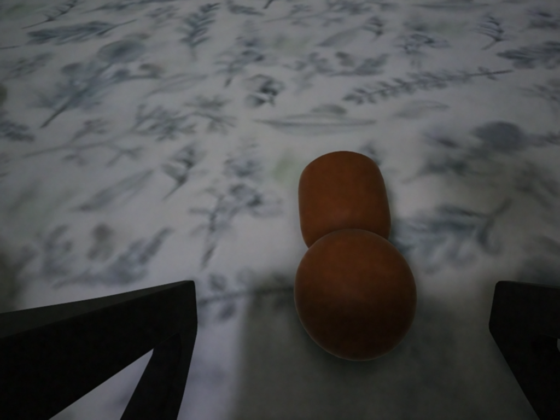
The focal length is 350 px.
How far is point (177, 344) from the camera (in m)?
0.076
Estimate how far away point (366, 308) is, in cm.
8.7
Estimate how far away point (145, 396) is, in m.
0.068
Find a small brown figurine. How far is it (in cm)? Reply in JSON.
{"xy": [362, 299], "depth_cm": 8.7}
